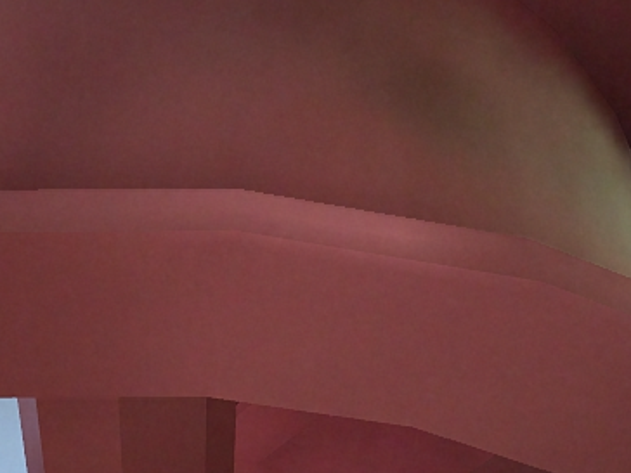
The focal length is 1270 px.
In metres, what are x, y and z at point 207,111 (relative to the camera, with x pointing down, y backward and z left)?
(-0.007, -0.073, 0.006)

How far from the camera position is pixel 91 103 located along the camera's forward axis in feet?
0.240

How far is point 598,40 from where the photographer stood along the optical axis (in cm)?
11.1

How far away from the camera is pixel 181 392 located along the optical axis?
6.0 cm

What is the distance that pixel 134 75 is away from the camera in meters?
0.076

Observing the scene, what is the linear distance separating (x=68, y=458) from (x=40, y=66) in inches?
0.96

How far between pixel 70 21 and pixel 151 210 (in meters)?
0.032

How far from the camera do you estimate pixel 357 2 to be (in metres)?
0.088

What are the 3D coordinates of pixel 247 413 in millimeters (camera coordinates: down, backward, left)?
(35, -248, 13)

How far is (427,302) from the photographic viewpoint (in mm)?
55

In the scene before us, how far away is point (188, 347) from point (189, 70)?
2.5cm

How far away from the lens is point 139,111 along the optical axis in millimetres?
73

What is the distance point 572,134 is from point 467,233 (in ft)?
0.133

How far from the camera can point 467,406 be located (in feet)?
0.201

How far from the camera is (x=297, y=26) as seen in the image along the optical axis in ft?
0.273

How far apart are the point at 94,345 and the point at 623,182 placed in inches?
2.06

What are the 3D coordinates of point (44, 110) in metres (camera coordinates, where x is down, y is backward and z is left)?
(-0.007, -0.073, 0.016)
